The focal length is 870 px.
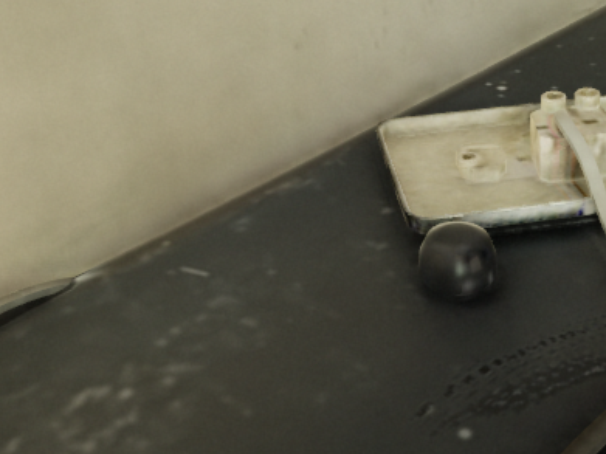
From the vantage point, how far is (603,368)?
0.732ft

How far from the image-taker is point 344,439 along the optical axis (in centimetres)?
21.4

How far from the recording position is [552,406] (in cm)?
21.4

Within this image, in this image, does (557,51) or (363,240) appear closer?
(363,240)

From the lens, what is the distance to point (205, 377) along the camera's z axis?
238 millimetres

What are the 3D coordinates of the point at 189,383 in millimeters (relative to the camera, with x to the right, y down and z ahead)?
(-30, 41, 237)

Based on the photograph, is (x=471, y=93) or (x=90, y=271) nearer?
(x=90, y=271)

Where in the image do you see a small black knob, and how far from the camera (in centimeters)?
(448,245), 25.0 centimeters

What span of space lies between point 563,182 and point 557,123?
2.2 cm

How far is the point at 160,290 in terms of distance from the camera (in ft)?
0.893

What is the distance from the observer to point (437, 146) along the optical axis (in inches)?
12.78

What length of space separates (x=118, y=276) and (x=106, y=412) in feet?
0.195

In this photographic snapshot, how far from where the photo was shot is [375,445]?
211 millimetres

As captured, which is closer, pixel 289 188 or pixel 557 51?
pixel 289 188

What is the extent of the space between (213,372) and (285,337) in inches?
0.90

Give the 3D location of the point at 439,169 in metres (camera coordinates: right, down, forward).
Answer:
(0.049, -0.021, 0.310)

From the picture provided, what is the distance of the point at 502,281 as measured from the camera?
0.849 feet

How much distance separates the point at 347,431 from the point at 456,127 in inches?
6.13
